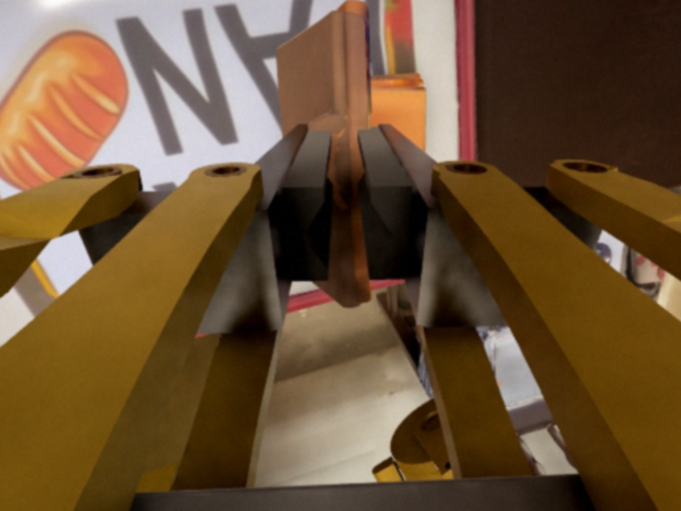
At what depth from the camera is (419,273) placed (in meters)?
0.059

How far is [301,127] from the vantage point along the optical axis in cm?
11.6

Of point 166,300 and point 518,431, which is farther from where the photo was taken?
point 518,431

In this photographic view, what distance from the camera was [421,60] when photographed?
282 mm

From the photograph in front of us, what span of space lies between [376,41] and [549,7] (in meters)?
0.160

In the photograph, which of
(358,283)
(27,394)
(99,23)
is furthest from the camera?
(99,23)

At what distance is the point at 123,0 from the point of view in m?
0.234

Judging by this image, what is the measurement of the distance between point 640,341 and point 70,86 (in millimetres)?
327

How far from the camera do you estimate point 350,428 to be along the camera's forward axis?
107.2cm

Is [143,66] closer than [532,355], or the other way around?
[532,355]

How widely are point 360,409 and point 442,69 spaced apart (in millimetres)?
1061

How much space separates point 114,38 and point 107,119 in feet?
0.173

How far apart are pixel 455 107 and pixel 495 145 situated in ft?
0.203

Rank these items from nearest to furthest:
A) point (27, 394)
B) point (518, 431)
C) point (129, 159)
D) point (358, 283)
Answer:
point (27, 394), point (358, 283), point (129, 159), point (518, 431)

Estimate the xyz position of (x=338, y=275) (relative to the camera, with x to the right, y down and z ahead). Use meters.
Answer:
(0.000, 0.008, 0.140)

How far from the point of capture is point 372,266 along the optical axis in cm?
7.1

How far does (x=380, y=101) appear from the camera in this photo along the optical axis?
262mm

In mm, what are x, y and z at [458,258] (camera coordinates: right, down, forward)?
(19, 0, 54)

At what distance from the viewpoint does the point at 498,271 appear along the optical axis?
2.9 centimetres

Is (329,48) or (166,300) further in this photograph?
(329,48)

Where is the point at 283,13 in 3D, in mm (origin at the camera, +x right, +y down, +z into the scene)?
(-40, -170, 251)

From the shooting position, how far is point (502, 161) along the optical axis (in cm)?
33.8

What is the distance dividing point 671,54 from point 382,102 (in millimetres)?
308
